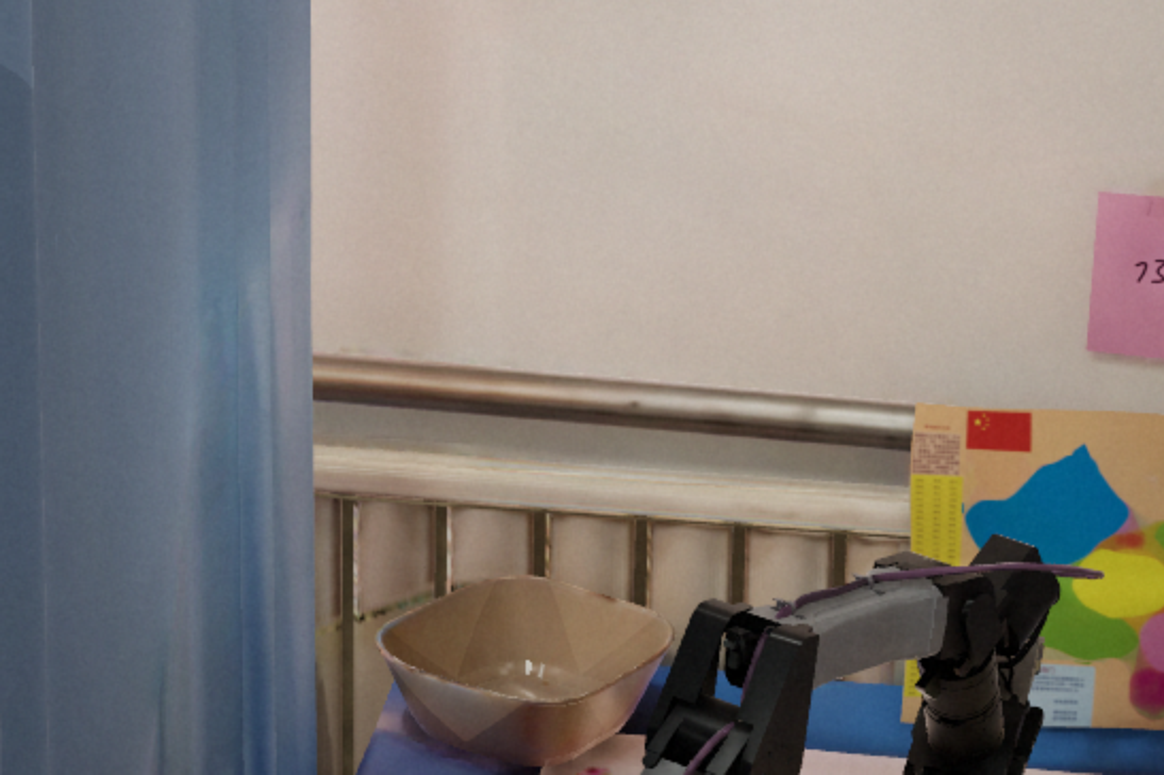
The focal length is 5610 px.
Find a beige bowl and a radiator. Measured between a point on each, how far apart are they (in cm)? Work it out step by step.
Beige bowl: at (537, 671), depth ≈ 455.5 cm
Radiator: at (775, 499), depth ≈ 454.5 cm
Gap in the image plane ≈ 23.9 cm
Depth gap = 455.5 − 454.5 = 1.0 cm
Total distance = √(gap in the image plane² + depth gap²) = √(23.9² + 1.0²) = 23.9 cm
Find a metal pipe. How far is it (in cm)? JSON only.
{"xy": [622, 401], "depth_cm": 452.2}
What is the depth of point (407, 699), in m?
4.44
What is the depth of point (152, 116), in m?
3.69
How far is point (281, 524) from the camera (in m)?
4.12
